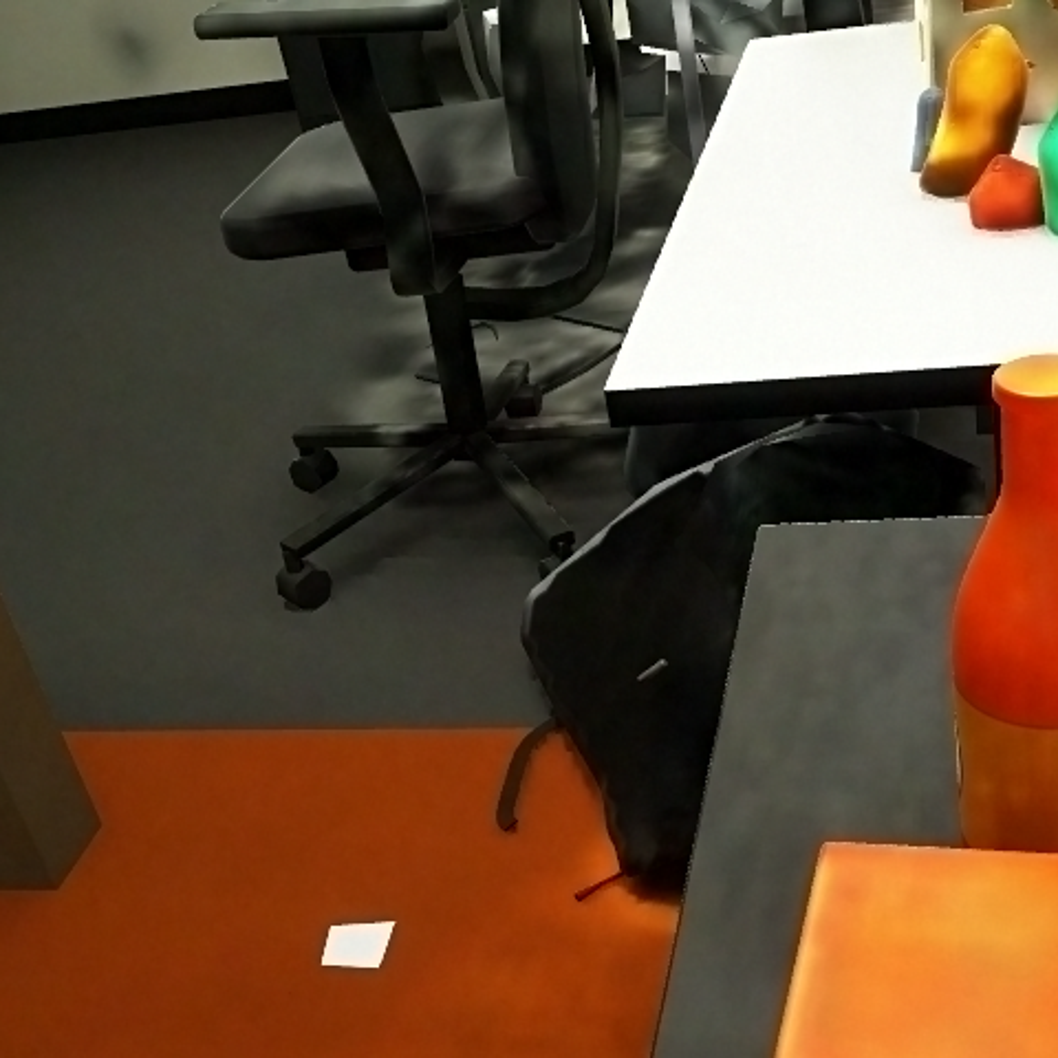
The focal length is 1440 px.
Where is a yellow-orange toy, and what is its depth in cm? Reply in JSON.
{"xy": [986, 71], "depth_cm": 88.6}
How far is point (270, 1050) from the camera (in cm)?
125.0
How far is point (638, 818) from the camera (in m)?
1.333
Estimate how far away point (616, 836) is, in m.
1.367
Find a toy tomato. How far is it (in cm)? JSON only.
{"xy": [1010, 188], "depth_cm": 85.7}
